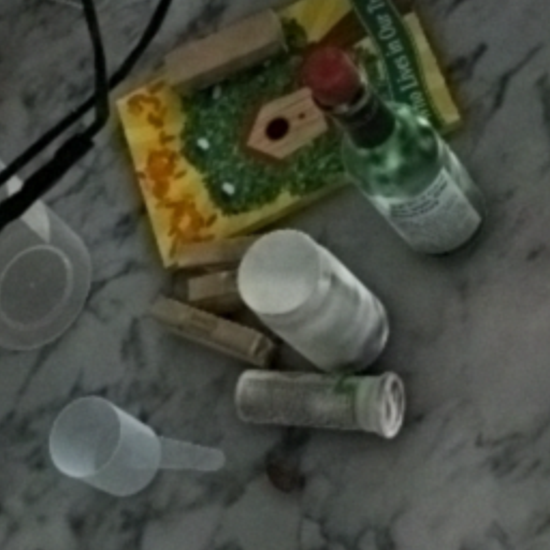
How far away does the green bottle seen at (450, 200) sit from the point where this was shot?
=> Maybe 0.786 m.
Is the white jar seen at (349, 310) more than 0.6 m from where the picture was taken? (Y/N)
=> Y
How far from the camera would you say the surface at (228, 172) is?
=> It's about 0.908 m away.
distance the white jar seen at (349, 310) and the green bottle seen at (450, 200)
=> Roughly 0.077 m.
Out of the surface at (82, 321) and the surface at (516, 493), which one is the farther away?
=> I think the surface at (82, 321).
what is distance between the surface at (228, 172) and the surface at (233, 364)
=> Looks like 0.119 m.
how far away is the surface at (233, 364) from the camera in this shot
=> Roughly 0.869 m from the viewpoint.
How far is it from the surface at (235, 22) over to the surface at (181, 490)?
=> Somewhere around 0.302 m.
